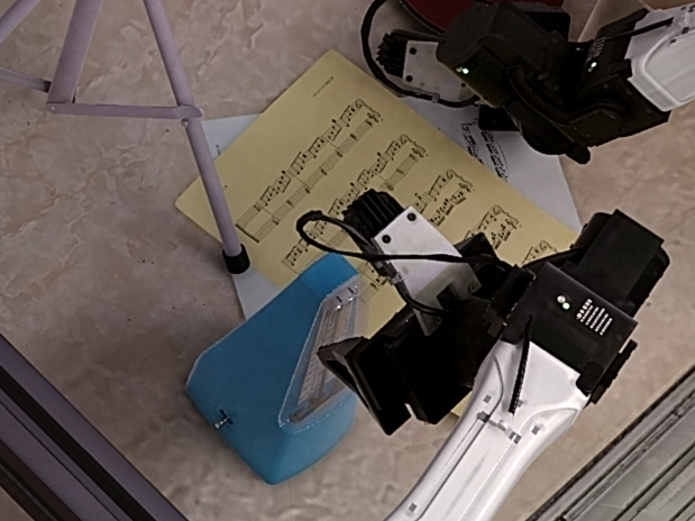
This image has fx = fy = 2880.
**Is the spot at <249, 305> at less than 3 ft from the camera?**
no

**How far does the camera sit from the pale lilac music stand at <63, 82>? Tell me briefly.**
Roughly 7.0 ft.

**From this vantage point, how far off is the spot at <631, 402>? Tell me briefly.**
Estimated at 7.4 ft.

